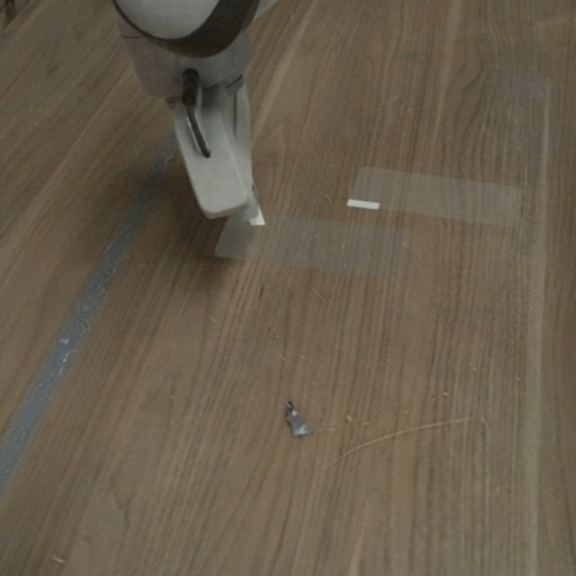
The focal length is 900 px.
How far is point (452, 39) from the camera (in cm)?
103.8
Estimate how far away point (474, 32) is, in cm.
104.8
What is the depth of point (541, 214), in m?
0.80
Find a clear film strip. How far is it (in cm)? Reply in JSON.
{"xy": [352, 256], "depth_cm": 71.2}
